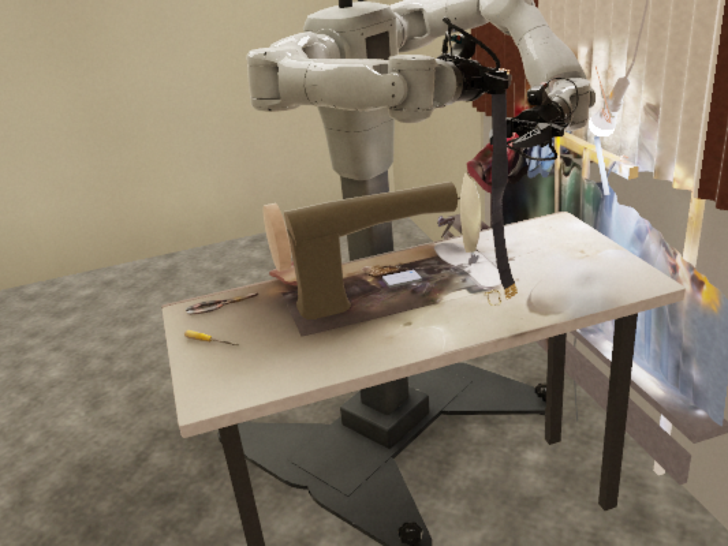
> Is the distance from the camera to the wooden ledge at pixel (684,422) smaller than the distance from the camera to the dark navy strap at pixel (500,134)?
No.
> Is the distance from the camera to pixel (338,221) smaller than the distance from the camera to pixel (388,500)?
Yes.
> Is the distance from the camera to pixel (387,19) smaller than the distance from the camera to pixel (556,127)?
No.
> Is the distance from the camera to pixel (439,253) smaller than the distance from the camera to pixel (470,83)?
No.
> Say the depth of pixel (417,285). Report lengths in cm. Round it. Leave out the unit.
171
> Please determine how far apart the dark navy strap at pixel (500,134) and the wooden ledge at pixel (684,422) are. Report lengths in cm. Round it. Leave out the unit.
87
